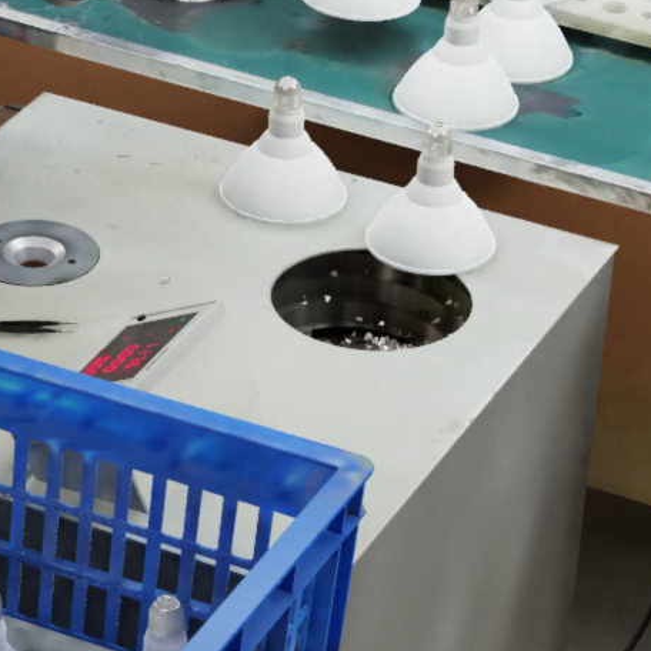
[request] Does point x=463, y=149 sit beyond the 400 cm mark from the camera? Write 1 for yes and 0 for no.
[reply] 0
[request] Does point x=420, y=466 sit beyond the 110 cm mark from the camera? Write 1 for yes and 0 for no.
[reply] 1
[request] Does point x=448, y=511 sit beyond the 140 cm mark from the camera? Write 1 for yes and 0 for no.
[reply] 1
